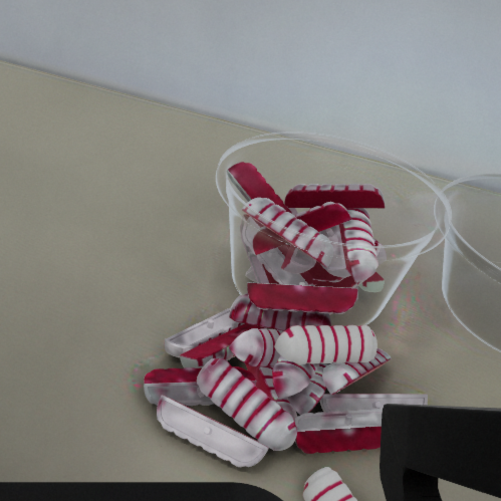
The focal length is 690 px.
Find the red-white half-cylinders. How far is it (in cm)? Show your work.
Location: (316, 425)
Edges: (337, 411), (340, 451)
Size in the image = √((340 − 337)² + (451 − 411)²) = 40 px
Actual size ≈ 1.8 cm
Depth = focal length × actual size / size in the image = 690 × 1.8 / 40 = 31.1 cm
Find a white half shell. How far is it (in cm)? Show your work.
Location: (176, 422)
Edges: (156, 408), (260, 460)
Size in the image = √((260 − 156)² + (460 − 408)²) = 116 px
Actual size ≈ 5.2 cm
Depth = focal length × actual size / size in the image = 690 × 5.2 / 116 = 30.9 cm
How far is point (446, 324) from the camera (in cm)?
40.1
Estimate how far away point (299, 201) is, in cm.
37.1
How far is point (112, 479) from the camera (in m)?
0.28
